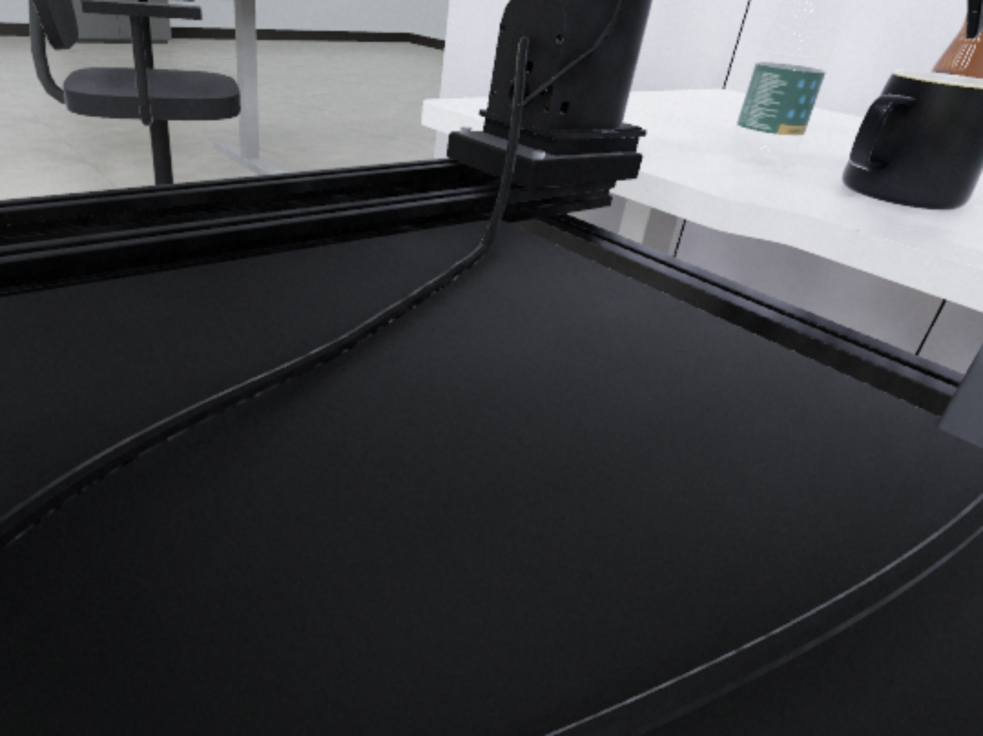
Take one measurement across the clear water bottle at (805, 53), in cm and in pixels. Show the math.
Physical size ≈ 5.8 cm
Edges: (762, 39), (829, 61)
Size in the image = √((829 − 762)² + (61 − 39)²) = 71 px
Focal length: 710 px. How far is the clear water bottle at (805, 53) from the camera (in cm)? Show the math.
Distance = focal length × physical size ÷ size in the image = 710 × 5.8 ÷ 71 = 58.0 cm
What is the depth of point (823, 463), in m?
0.24
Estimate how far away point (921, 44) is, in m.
0.90
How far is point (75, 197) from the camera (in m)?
0.37
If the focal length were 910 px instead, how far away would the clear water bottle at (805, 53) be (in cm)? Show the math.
Distance = focal length × physical size ÷ size in the image = 910 × 5.8 ÷ 71 = 74.3 cm
